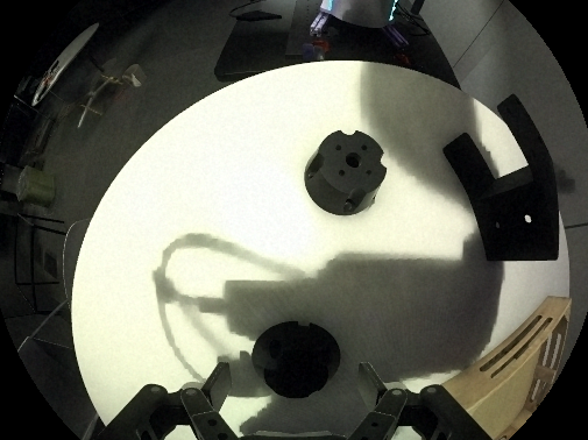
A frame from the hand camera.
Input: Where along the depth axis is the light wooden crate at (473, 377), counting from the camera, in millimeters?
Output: 118
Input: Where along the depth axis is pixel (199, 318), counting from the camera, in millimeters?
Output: 153
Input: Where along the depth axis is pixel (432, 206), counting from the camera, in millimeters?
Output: 164
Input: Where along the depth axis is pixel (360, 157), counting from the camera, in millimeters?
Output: 132
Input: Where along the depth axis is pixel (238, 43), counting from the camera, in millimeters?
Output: 370
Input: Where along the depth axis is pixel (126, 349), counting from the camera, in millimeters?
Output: 146
